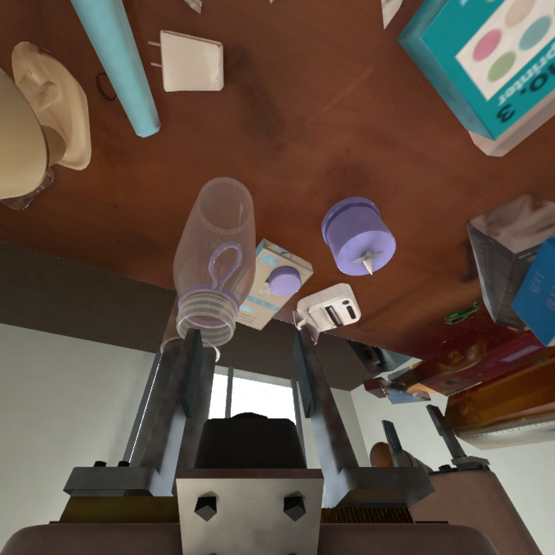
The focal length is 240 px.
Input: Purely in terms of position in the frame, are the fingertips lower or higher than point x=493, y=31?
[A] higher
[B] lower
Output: [B]
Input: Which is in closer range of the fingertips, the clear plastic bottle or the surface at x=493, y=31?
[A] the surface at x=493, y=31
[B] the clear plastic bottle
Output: [B]
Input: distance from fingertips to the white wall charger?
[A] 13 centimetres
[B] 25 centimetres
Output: [B]
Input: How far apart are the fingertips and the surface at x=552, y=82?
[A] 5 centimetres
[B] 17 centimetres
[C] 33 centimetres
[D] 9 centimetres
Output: [C]
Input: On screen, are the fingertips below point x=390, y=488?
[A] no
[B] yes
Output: [A]
